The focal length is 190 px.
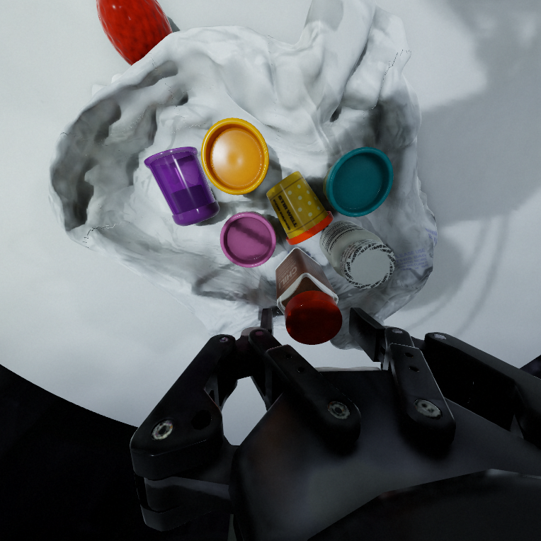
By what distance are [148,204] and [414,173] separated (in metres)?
0.262

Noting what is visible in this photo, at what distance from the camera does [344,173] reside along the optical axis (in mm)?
155

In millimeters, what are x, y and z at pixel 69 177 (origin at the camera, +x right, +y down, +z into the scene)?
(-154, -71, 146)

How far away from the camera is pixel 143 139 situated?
6.47 inches

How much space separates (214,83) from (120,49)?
6.5 cm

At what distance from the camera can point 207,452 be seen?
5.2 cm

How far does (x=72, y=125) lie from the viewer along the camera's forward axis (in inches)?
4.97

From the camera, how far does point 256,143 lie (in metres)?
0.145

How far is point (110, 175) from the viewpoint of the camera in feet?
0.560

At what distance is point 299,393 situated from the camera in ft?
0.202

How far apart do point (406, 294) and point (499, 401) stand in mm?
111

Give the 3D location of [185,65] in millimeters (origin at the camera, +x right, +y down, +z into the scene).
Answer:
(-59, -142, 134)

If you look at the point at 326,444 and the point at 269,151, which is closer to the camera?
the point at 326,444

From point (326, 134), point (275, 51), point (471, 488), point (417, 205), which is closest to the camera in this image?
point (471, 488)

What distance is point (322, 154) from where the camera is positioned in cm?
17.4

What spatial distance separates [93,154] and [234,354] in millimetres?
188

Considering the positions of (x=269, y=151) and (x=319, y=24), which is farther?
(x=269, y=151)
